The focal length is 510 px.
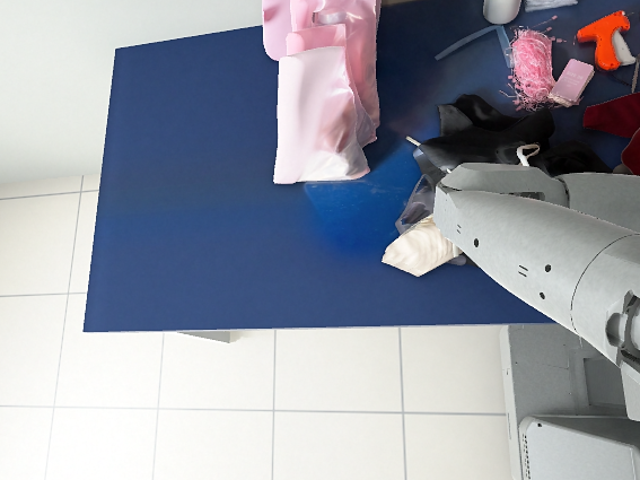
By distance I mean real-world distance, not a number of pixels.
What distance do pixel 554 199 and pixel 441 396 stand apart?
1.125 m

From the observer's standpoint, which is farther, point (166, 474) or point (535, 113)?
point (166, 474)

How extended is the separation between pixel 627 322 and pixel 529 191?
303mm

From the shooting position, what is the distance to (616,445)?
1.149 m

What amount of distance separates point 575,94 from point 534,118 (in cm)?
9.1

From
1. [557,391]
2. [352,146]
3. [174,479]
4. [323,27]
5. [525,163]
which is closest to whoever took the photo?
[525,163]

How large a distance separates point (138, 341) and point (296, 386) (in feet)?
2.164

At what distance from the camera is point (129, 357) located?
76.65 inches

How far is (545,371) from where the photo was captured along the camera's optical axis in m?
1.414

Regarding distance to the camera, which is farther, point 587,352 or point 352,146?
point 587,352

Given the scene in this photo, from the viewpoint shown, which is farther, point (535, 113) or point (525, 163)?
point (535, 113)

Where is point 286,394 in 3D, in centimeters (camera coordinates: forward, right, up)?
(178.6, -12.0, -54.8)

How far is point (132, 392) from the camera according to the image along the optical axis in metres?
1.906

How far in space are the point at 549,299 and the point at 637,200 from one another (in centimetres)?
31.1

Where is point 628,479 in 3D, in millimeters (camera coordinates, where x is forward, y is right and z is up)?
(1121, 675, -525)

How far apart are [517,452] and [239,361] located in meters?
0.962

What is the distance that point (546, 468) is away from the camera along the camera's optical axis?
1241 millimetres

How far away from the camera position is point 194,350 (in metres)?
1.900

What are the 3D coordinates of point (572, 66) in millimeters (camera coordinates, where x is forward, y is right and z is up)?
(1075, 523, 360)

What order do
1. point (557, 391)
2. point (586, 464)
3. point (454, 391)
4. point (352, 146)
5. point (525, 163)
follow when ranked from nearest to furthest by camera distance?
point (525, 163), point (352, 146), point (586, 464), point (557, 391), point (454, 391)

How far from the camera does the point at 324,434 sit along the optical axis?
5.654 ft

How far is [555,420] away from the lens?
4.166 feet

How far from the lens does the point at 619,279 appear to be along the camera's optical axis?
43.9cm
